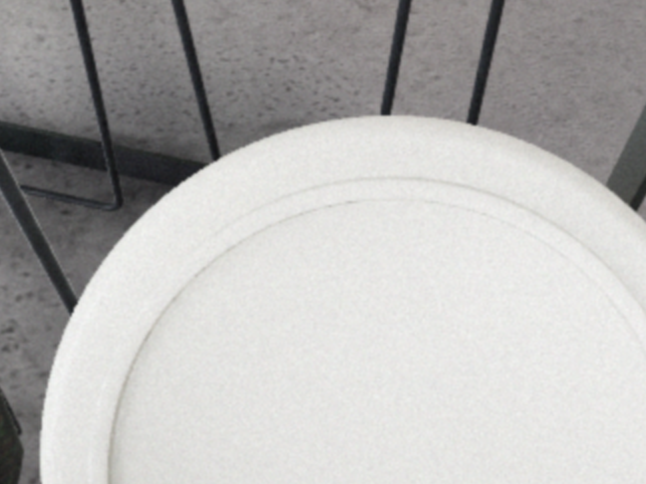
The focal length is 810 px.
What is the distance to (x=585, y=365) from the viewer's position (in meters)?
0.081

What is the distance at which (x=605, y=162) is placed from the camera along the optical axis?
30.1cm

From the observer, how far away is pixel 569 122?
31.2cm

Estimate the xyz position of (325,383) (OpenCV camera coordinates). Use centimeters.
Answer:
(0.0, 1.5, 8.2)

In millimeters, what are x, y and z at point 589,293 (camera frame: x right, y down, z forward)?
(27, 5, 80)

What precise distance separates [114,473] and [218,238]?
0.027 metres

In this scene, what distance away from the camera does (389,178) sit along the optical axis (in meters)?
0.080

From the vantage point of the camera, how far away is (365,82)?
12.60 inches

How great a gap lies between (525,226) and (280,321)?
26 mm

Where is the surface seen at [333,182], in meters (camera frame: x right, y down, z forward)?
(0.001, -0.006, 0.081)

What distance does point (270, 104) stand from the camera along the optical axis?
0.311 metres

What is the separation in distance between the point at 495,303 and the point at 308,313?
0.019 meters

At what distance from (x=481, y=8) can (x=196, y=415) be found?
0.301m

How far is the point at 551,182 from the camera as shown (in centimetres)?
8.0

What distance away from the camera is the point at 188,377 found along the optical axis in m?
0.082

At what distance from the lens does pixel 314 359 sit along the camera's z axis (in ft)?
0.268
